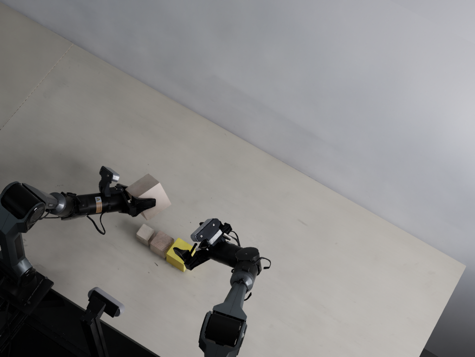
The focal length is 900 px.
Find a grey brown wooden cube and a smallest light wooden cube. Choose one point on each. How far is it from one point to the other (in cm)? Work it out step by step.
Grey brown wooden cube: at (162, 242), depth ≈ 252.5 cm
Smallest light wooden cube: at (144, 234), depth ≈ 254.4 cm
Difference across the image ≈ 5.7 cm
Depth difference = 254.4 − 252.5 = 1.9 cm
Straight-line distance = √(difference across the image² + depth difference²) = √(5.7² + 1.9²) = 6.0 cm
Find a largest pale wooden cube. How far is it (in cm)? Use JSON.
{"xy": [138, 188], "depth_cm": 245.6}
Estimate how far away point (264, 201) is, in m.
2.658
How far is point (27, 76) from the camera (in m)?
2.795
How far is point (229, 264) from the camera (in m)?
2.254
